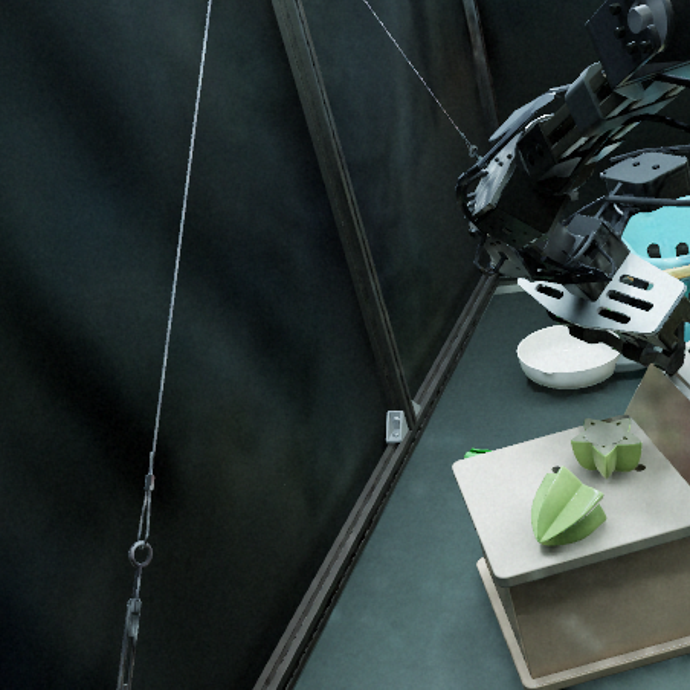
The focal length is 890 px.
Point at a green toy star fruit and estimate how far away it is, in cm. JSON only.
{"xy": [594, 451], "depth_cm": 63.5}
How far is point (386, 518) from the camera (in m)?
0.864
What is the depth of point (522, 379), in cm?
103.7
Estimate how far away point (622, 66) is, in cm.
33.1
